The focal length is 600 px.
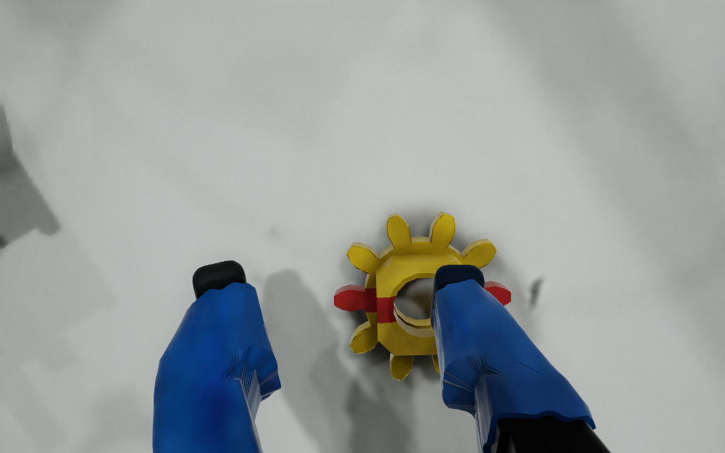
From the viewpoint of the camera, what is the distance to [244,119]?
0.533 feet

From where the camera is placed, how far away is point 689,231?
0.164m

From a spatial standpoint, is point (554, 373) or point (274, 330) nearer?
point (554, 373)

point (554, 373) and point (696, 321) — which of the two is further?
point (696, 321)

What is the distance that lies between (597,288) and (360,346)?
68 millimetres

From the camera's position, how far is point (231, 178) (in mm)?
165

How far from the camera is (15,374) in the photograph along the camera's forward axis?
0.175m

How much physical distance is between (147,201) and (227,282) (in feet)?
0.191

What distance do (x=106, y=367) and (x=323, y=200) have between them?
0.262 ft

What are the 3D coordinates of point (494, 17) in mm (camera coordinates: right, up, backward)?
(34, 55, -157)

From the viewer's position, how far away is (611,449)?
17.4 cm

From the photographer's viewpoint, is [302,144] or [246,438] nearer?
[246,438]

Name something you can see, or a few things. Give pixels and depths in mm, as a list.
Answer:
- pinion (379, 296): 150 mm

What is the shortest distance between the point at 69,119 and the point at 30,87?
13 mm

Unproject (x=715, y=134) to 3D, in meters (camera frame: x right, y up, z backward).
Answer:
(0.094, 0.025, -0.160)

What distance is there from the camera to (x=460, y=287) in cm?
12.0

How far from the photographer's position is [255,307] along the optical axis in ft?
0.388

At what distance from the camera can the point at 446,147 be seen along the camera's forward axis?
16.2 cm
